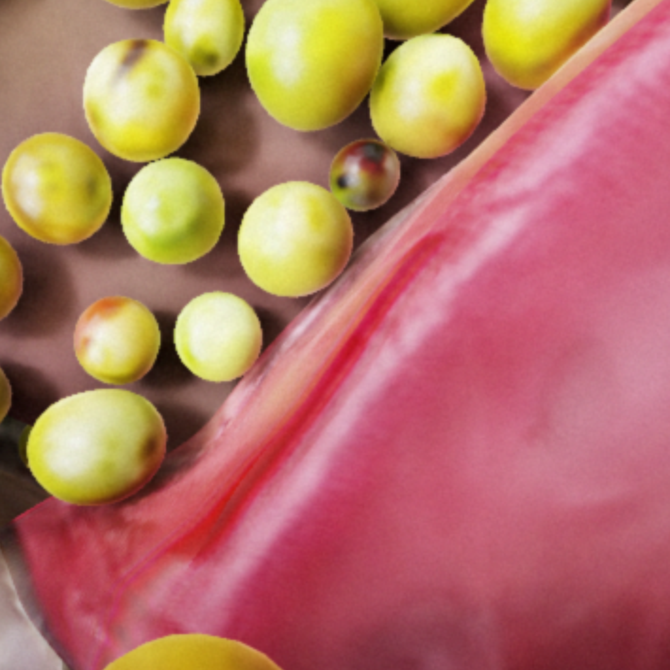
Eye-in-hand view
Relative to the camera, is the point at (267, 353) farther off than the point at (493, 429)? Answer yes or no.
yes
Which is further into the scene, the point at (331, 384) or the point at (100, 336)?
the point at (100, 336)
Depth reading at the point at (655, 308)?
17.4 centimetres
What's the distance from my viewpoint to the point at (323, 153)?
21.7 centimetres
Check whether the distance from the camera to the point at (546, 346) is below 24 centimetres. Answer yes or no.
yes
